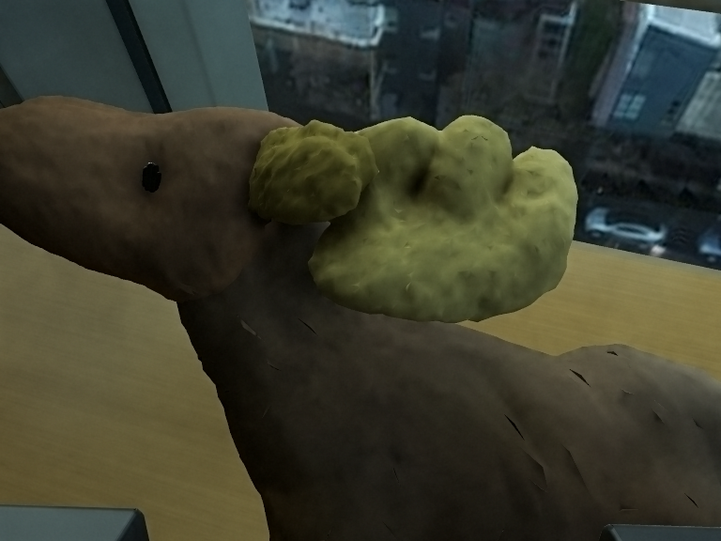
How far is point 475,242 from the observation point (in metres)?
0.11

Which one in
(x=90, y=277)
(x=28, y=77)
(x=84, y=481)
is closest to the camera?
(x=84, y=481)

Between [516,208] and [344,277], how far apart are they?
0.112 feet

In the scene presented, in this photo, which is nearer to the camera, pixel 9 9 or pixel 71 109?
pixel 71 109

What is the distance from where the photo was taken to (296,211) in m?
0.11

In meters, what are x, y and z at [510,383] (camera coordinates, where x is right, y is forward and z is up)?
(0.031, 0.121, -0.023)

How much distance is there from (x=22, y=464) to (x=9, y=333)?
0.325 ft

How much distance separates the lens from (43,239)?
0.372 ft

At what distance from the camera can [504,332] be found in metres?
0.41

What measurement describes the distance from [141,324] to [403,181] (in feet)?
1.16

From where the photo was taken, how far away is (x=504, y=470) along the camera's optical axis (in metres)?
0.11

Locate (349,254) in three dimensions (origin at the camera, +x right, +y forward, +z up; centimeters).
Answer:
(-0.2, 10.8, 0.3)

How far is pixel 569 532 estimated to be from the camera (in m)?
0.11

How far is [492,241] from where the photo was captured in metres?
0.11

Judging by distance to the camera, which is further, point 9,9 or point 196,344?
point 9,9

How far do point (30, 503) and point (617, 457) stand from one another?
1.191 feet

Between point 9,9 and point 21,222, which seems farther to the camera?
point 9,9

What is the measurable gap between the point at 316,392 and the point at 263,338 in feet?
0.05

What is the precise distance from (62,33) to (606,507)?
2.150 feet

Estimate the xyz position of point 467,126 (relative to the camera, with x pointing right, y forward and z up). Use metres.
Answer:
(0.021, 0.114, 0.028)

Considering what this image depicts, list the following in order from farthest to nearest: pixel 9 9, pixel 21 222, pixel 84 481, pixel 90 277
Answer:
pixel 9 9, pixel 90 277, pixel 84 481, pixel 21 222

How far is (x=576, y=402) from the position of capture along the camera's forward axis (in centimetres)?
12.0

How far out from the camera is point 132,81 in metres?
0.72
